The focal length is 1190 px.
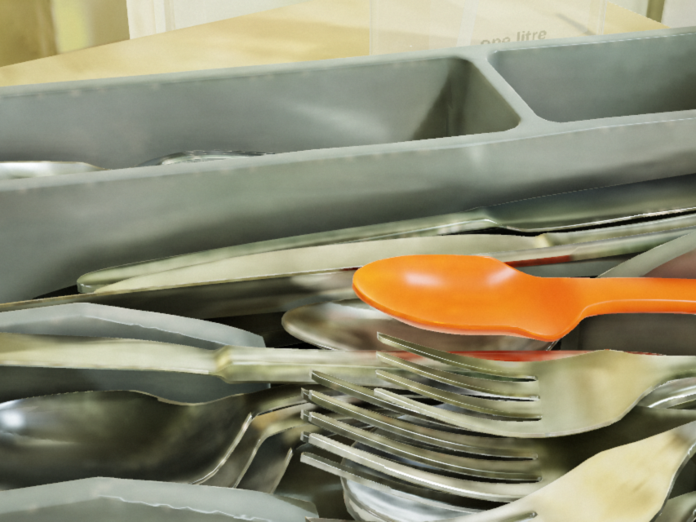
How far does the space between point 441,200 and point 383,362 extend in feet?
0.32

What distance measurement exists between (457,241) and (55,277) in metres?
0.12

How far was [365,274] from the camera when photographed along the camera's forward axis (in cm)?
30.0

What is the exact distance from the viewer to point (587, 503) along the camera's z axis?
0.23 meters

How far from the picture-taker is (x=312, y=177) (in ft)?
1.14

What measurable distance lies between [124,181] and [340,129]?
10.3 centimetres

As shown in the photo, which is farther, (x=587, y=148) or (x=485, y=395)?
(x=587, y=148)

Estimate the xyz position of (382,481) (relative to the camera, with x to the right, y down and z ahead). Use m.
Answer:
(0.007, 0.046, 0.246)

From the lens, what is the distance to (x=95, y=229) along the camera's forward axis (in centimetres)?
33.7

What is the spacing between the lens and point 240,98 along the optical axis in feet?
1.31

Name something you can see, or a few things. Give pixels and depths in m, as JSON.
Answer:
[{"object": "orange spoon", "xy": [416, 297], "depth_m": 0.305}, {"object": "knife", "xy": [602, 208], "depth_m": 0.359}, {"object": "metal fork", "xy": [591, 400], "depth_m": 0.258}]

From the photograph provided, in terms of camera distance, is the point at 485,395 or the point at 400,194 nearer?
the point at 485,395

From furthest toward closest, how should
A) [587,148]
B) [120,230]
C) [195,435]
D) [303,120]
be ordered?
[303,120], [587,148], [120,230], [195,435]

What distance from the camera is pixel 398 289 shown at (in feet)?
1.00

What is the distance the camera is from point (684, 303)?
11.92 inches

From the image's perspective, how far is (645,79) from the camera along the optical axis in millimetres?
434

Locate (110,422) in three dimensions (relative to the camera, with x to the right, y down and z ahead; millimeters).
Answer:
(-55, 38, 278)

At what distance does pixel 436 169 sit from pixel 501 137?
0.02 metres
